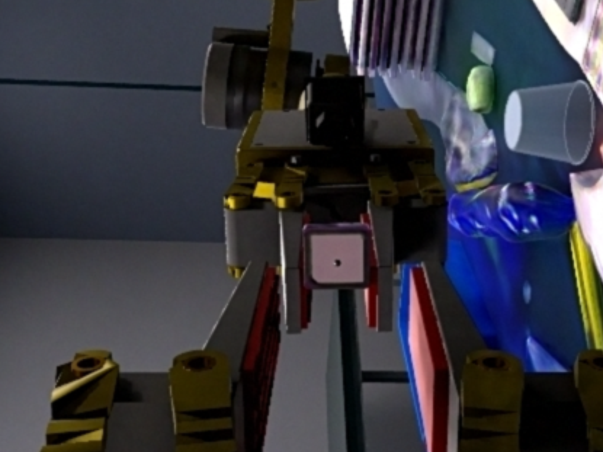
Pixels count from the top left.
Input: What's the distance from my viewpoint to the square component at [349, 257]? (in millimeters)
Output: 263 mm
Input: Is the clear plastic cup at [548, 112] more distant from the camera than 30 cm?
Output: yes
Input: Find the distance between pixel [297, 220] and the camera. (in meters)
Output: 0.309 m
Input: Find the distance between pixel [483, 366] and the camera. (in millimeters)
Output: 146 mm
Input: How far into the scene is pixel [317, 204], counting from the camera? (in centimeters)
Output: 35.2 cm
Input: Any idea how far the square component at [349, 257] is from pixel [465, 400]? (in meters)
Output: 0.129 m
